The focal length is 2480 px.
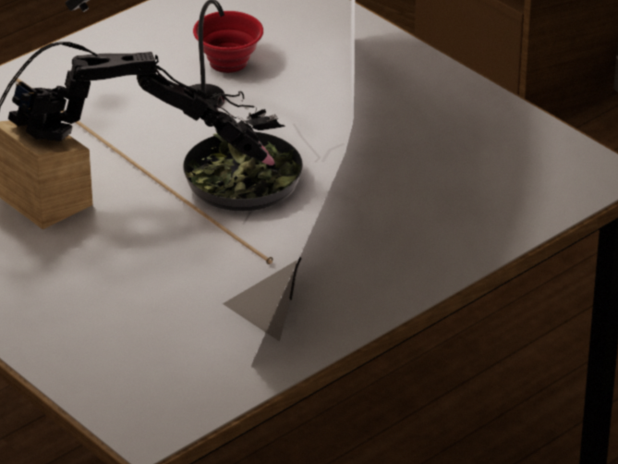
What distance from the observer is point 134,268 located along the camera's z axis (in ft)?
14.065

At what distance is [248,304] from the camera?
420.4 centimetres

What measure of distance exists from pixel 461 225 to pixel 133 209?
586 millimetres

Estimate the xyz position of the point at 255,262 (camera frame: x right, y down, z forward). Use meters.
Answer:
(-0.093, 0.052, 4.302)

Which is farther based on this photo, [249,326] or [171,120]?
[171,120]

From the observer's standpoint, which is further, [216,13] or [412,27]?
[412,27]

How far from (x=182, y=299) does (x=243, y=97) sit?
1.502 ft

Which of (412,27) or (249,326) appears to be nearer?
(249,326)

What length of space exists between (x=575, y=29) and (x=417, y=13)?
439mm

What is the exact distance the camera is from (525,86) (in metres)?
5.819

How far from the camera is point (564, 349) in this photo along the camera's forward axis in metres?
5.277

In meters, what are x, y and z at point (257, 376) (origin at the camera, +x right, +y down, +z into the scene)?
(-0.085, 0.237, 4.052)

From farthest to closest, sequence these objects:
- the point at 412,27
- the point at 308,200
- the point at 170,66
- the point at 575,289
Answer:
the point at 412,27, the point at 575,289, the point at 170,66, the point at 308,200

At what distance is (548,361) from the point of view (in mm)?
5244

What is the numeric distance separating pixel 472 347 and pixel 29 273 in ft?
4.326

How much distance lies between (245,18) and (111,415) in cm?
111.4

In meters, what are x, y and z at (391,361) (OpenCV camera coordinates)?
(0.174, 0.275, 5.245)

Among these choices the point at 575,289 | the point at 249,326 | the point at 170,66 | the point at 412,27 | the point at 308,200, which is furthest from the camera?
the point at 412,27

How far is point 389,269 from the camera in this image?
4.284 meters

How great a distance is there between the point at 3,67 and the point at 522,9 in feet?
4.874

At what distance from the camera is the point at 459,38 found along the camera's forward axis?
236.21 inches

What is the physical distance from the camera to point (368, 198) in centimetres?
445.4

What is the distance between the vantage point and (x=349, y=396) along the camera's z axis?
5.152 m
